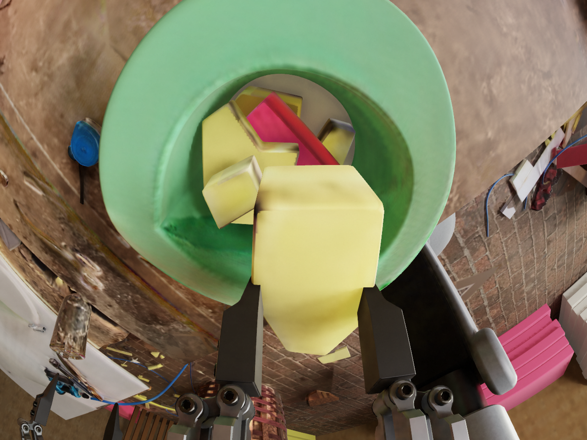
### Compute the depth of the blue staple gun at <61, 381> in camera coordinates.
approx. 0.645 meters

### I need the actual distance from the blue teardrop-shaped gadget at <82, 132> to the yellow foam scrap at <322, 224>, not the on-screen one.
approx. 0.340 meters

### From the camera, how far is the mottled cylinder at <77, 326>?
approx. 0.407 meters

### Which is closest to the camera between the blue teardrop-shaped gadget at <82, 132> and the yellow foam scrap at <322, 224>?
the yellow foam scrap

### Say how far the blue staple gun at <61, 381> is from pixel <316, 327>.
approx. 1.153 meters

